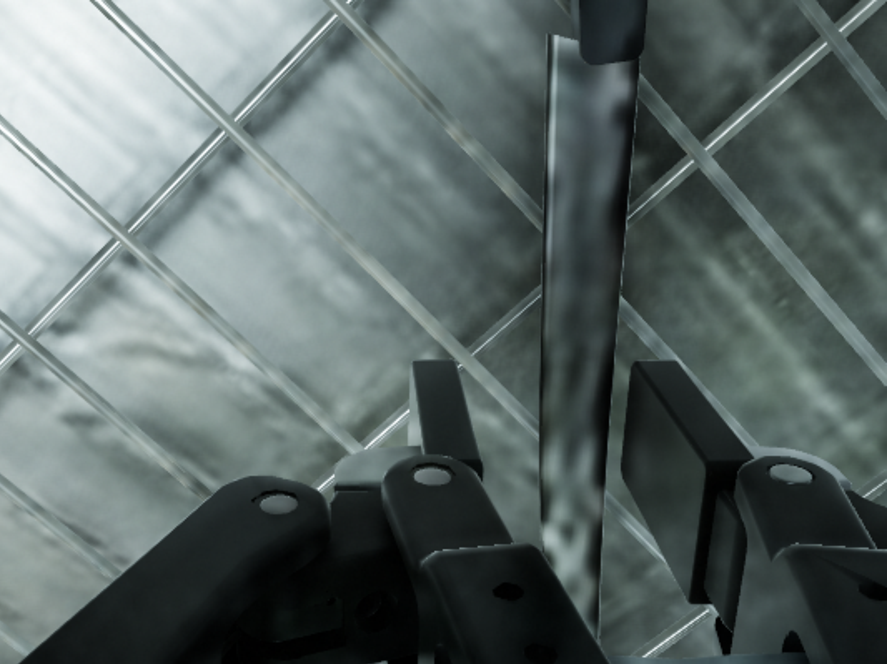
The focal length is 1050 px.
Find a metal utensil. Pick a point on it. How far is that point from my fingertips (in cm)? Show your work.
Where the fingertips would meet: at (538, 413), depth ≈ 17.3 cm
Metal utensil: at (583, 242), depth ≈ 16.7 cm
Ahead = object depth − fingertip depth = 16.7 − 17.3 = -0.6 cm
Right of the fingertips ≈ 0.6 cm
Down from the fingertips ≈ -2.8 cm
Straight-line distance = √(ahead² + right² + down²) = √((-0.6)² + 0.6² + (-2.8)²) = 2.9 cm
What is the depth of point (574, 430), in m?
0.178
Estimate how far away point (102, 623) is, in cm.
9.9
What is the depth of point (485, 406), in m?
0.222
